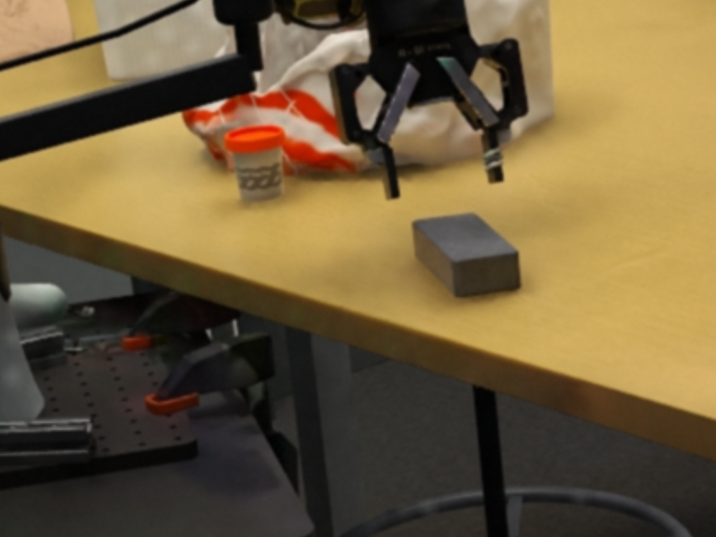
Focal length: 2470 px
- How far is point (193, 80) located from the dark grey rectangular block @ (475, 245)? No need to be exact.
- ~0.4 m
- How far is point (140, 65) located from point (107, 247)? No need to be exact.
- ~0.6 m
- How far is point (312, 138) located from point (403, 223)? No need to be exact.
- ~0.2 m
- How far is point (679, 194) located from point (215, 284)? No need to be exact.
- ~0.4 m
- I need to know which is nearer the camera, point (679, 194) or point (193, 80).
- point (193, 80)
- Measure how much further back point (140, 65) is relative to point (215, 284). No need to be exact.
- ~0.7 m
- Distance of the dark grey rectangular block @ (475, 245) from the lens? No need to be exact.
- ~1.8 m
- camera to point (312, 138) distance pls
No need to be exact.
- ~2.1 m
